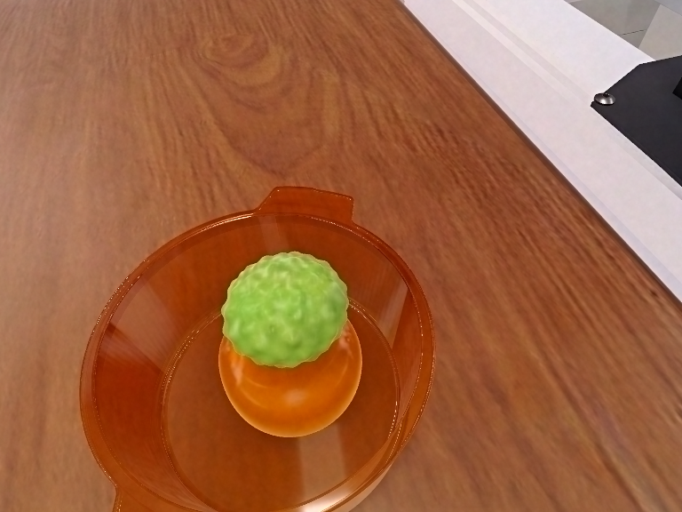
Measured from the camera, the toy vegetable is 11 centimetres away.
To grasp the toy vegetable, the gripper must open about 4 centimetres.
